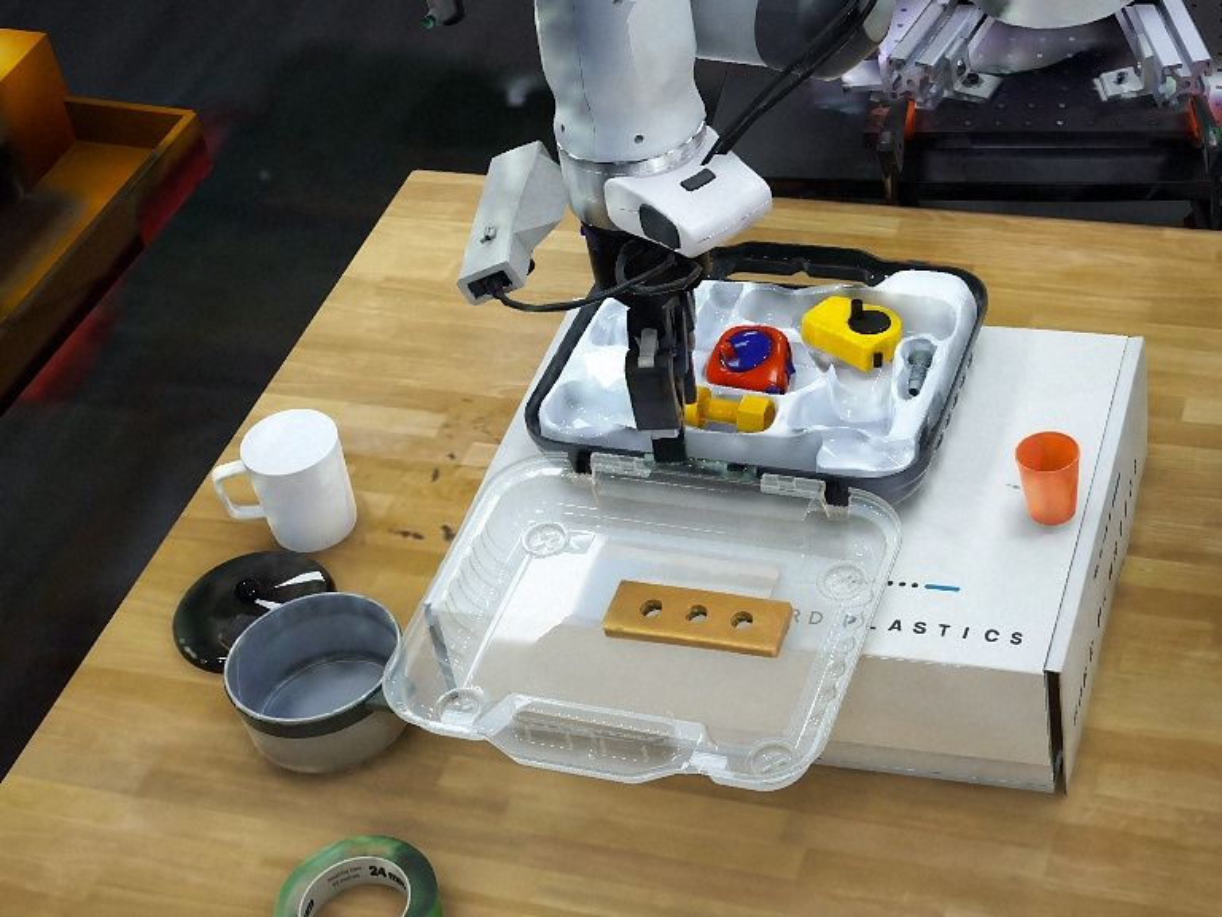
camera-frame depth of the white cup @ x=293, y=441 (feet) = 6.1
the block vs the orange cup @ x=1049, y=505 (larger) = block
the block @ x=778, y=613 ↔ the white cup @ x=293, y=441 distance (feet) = 1.5
